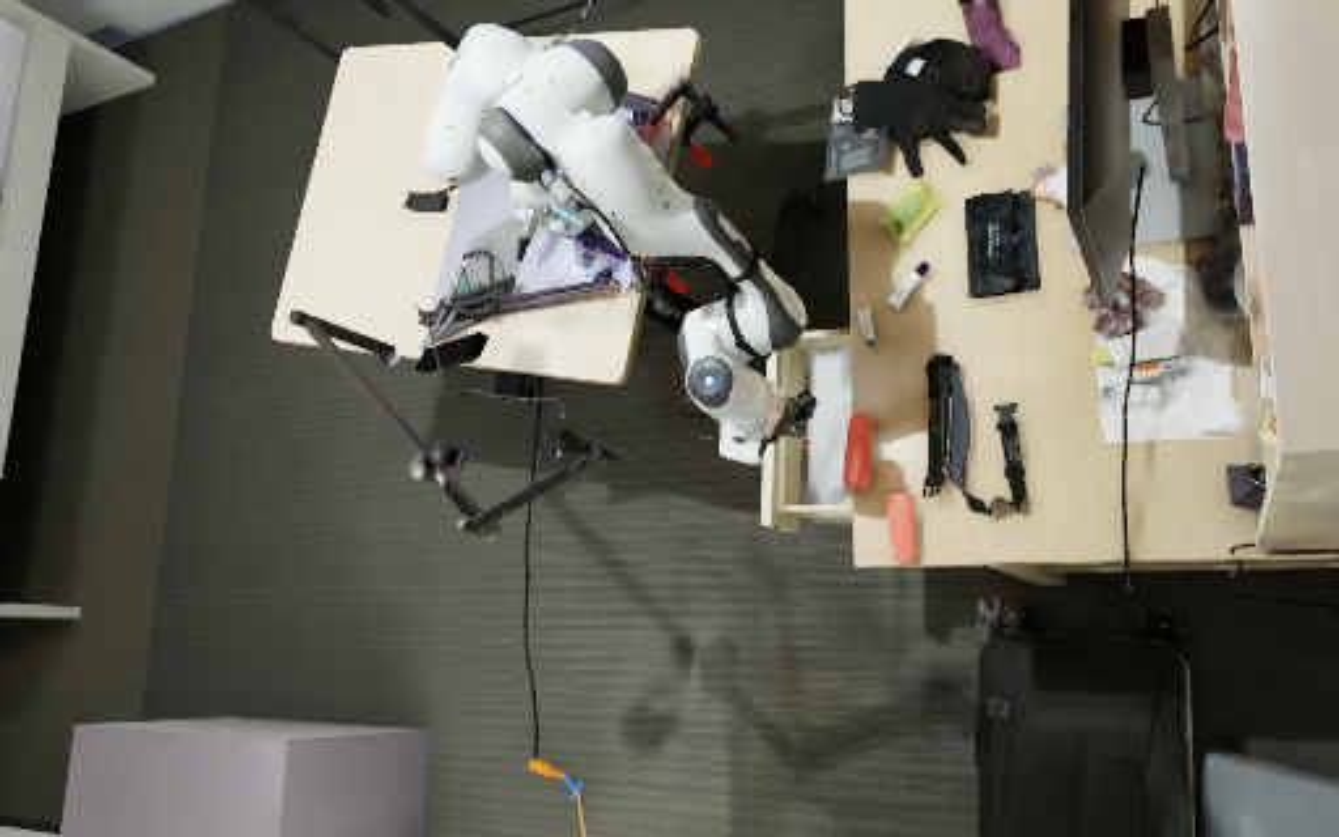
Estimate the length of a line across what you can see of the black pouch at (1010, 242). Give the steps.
True size ~ 10.5 cm
Edge pixels: (967, 244), (1037, 241)
Size in the image = sqrt((1037 - 967)**2 + (244 - 241)**2) = 70 px
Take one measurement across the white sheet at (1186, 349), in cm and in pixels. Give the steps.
True size ~ 25.0 cm
Edge pixels: (1186, 266), (1186, 438)
Size in the image = 438 - 266 = 172 px
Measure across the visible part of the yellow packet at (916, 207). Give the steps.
True size ~ 8.2 cm
Edge pixels: (894, 233), (929, 193)
Size in the image = sqrt((929 - 894)**2 + (233 - 193)**2) = 53 px
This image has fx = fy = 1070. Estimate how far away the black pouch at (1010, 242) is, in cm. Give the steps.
Depth = focal length * true size / size in the image = 1070 * 10.5 / 70 = 160.5 cm
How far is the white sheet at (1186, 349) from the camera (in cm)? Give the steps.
Depth = focal length * true size / size in the image = 1070 * 25.0 / 172 = 155.5 cm
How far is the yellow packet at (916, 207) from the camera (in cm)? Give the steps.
Depth = focal length * true size / size in the image = 1070 * 8.2 / 53 = 165.5 cm
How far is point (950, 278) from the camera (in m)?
1.713
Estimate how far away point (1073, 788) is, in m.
1.973
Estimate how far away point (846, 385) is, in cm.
198.7
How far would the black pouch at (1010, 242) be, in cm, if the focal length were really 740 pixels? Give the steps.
Depth = focal length * true size / size in the image = 740 * 10.5 / 70 = 111.0 cm
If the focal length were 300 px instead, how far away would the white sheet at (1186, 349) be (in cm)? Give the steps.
Depth = focal length * true size / size in the image = 300 * 25.0 / 172 = 43.6 cm
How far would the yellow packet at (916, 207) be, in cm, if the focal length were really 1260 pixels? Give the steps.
Depth = focal length * true size / size in the image = 1260 * 8.2 / 53 = 194.9 cm
